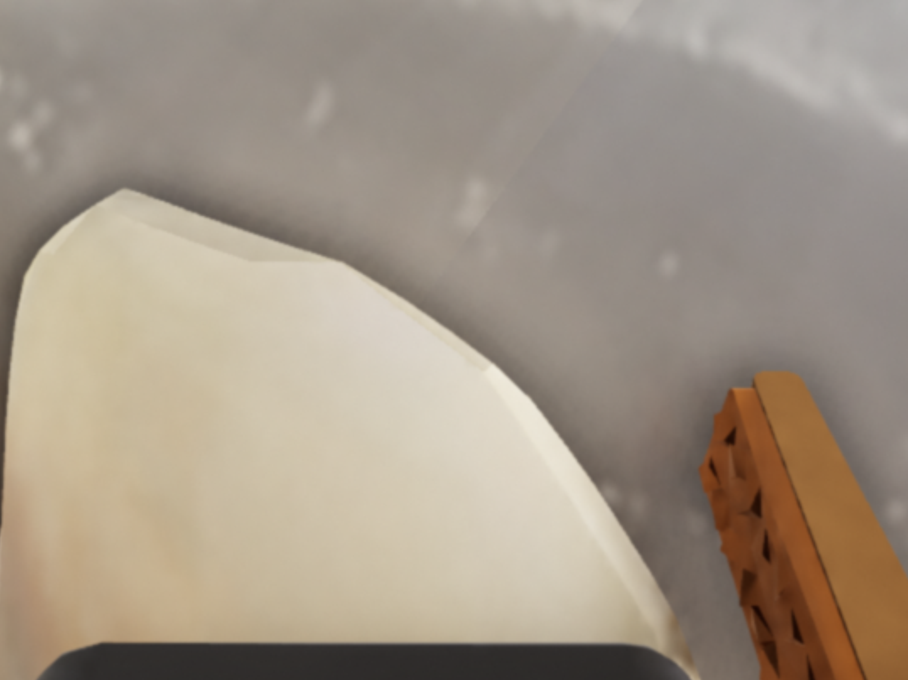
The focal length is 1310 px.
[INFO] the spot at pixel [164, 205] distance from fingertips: 0.026 metres
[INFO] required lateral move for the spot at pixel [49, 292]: left
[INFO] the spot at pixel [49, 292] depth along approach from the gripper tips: 0.008 metres
